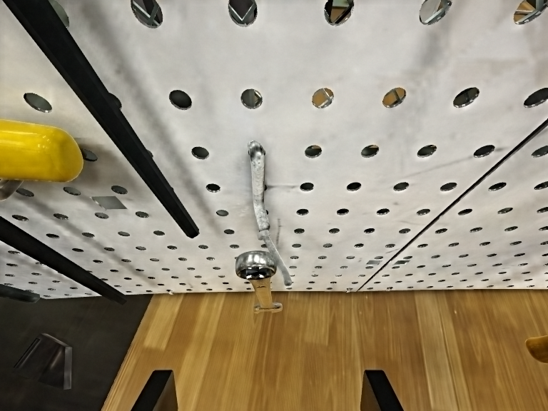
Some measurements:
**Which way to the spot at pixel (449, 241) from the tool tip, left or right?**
I'm going with right.

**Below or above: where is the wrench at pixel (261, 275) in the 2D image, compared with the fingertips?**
In the 2D image, the wrench at pixel (261, 275) is above the fingertips.

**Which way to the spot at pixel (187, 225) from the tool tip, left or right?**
I'm going with left.

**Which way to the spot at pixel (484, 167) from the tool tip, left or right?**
I'm going with right.

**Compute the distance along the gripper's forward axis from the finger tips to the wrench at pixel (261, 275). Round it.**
3 cm in the pointing direction.

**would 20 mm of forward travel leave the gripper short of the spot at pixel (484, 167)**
Yes

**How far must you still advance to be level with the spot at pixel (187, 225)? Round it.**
Roughly 3 cm.

